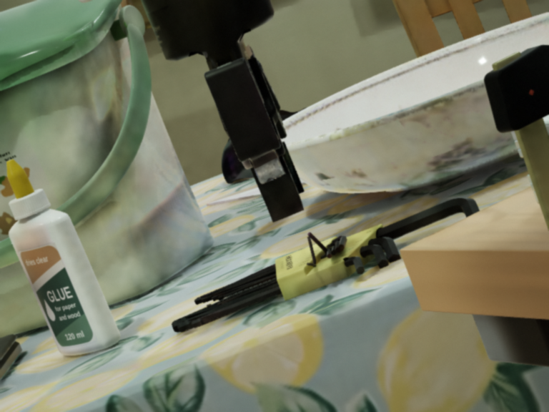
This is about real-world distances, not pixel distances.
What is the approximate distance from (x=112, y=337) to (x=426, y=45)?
101.1cm

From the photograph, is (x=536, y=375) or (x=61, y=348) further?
(x=61, y=348)

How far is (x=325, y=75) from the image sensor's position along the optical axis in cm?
290.1

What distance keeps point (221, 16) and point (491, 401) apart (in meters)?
0.292

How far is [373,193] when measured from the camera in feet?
5.061

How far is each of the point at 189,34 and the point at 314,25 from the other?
5.538 ft

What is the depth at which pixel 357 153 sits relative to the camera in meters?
1.412

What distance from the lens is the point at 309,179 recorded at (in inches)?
58.45

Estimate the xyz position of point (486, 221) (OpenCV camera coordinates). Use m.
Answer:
(0.098, 0.007, 0.890)

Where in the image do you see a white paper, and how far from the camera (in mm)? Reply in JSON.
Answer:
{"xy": [238, 194], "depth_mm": 1826}

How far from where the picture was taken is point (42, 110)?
57.30 inches

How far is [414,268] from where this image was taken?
89.8 centimetres

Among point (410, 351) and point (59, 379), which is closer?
point (410, 351)

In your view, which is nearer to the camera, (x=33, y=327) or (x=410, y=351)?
(x=410, y=351)

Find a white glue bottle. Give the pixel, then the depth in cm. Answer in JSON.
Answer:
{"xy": [63, 282], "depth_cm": 132.7}

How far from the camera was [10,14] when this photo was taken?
151.1cm

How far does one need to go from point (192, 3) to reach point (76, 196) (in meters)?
0.288

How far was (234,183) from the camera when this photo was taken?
1945mm

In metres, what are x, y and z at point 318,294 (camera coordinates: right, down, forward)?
(0.028, 0.056, 1.235)
